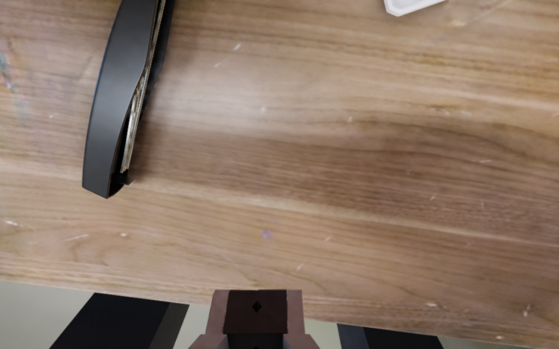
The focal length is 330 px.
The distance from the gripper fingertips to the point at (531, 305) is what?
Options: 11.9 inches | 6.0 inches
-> 11.9 inches
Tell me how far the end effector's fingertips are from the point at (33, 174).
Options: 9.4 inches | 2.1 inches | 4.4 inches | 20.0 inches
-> 9.4 inches
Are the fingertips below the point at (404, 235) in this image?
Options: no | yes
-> yes
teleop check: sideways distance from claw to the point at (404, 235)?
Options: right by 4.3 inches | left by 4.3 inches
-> right by 4.3 inches
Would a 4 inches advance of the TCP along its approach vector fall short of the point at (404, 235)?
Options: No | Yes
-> Yes
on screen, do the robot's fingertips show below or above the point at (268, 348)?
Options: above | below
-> above
